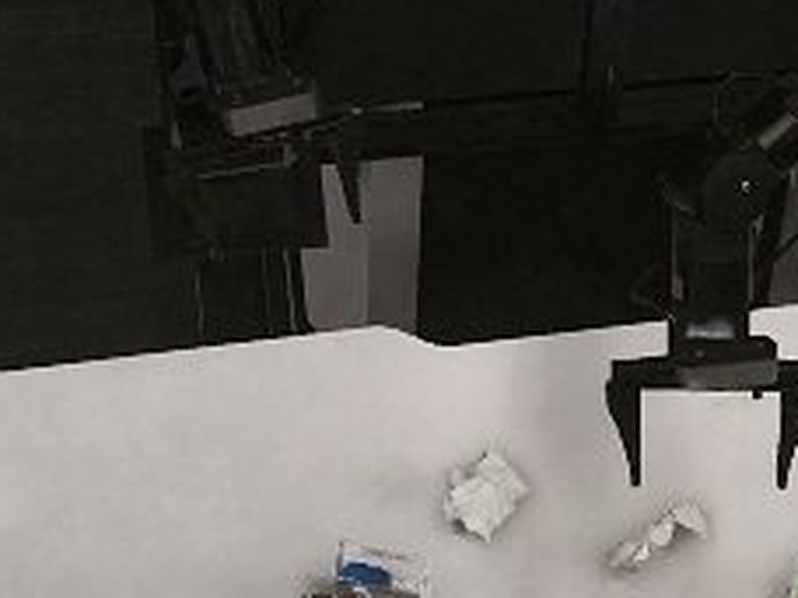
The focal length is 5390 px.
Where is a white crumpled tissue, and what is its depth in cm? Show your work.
Position in the image: (481, 498)
Edge pixels: (452, 469), (508, 514)
Size in the image = √((508 − 452)² + (514 − 469)²) = 72 px
True size ≈ 5.6 cm
Depth = focal length × true size / size in the image = 5390 × 5.6 / 72 = 419.2 cm
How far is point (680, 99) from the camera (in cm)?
440.5
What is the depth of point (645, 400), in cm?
427.4
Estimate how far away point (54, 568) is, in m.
4.19
